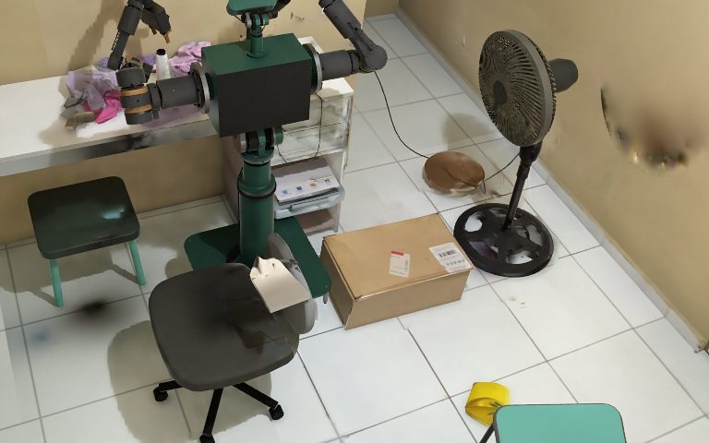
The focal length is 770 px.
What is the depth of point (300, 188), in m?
3.382
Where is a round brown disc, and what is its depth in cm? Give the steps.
Position in the image: (461, 177)
Opposite edges: (425, 174), (484, 174)
Apparent size = 484 - 425 = 59 px
Physical size: about 30.8 cm
Distance from the camera = focal length * physical size / apparent size = 770 * 30.8 / 59 = 402.0 cm
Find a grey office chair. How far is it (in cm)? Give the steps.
Position in the image: (246, 327)
Opposite edges: (169, 372), (314, 309)
Apparent size = sqrt((314 - 169)^2 + (372 - 309)^2) = 158 px
Physical size: about 52.4 cm
Distance from the camera = focal length * physical size / apparent size = 770 * 52.4 / 158 = 255.4 cm
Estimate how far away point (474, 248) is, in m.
3.639
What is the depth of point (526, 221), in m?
3.798
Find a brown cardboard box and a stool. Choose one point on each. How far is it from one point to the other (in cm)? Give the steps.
Brown cardboard box: pixel (413, 270), depth: about 328.3 cm
Stool: pixel (85, 212), depth: about 313.2 cm
Offset in the image plane: about 135.9 cm
Depth offset = 328.3 - 313.2 = 15.1 cm
Total distance = sqrt(offset in the image plane^2 + depth offset^2) = sqrt(135.9^2 + 15.1^2) = 136.7 cm
